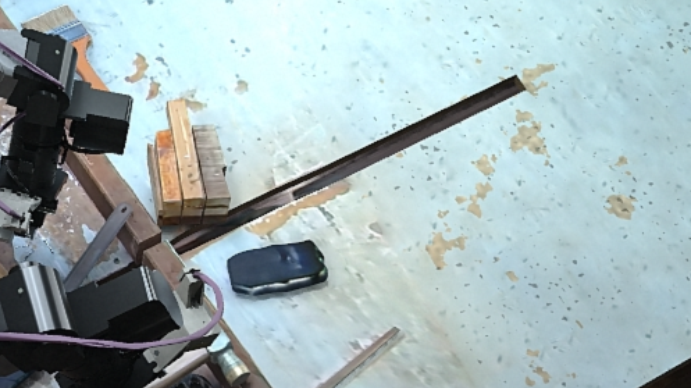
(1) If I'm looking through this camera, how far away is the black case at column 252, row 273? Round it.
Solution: 2.5 metres.
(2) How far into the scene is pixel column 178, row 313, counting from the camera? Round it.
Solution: 1.9 metres.
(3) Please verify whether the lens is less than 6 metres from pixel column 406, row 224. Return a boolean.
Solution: True
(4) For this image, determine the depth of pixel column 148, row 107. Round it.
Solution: 2.7 metres.
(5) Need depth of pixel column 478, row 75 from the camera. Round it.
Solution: 2.8 metres.
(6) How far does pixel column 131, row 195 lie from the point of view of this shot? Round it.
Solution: 2.6 metres.
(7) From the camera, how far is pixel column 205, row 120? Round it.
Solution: 2.7 metres.
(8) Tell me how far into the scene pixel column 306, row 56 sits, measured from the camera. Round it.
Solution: 2.8 metres.
